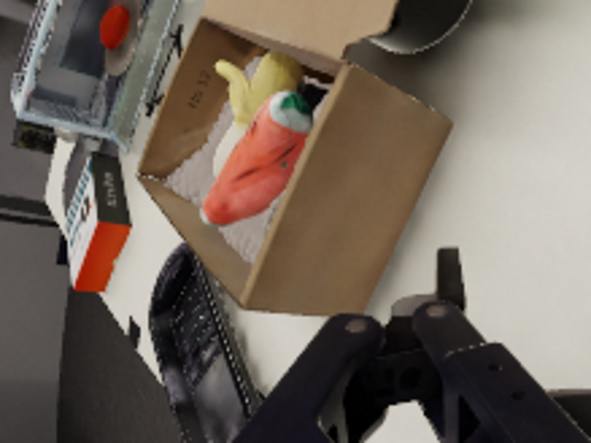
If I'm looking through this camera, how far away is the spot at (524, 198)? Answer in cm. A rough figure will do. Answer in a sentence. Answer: The spot at (524, 198) is at a depth of 31 cm.
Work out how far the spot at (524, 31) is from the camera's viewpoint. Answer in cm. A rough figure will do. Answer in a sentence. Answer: From the lens, the spot at (524, 31) is about 32 cm away.
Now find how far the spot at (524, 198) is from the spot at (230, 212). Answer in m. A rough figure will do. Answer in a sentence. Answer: Taking depth into account, the spot at (230, 212) and the spot at (524, 198) are 0.22 m apart.
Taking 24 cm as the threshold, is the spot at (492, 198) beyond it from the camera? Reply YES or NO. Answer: YES
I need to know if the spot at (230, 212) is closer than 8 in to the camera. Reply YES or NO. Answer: NO
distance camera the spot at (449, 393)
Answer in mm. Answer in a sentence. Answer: The range from the camera to the spot at (449, 393) is 100 mm.
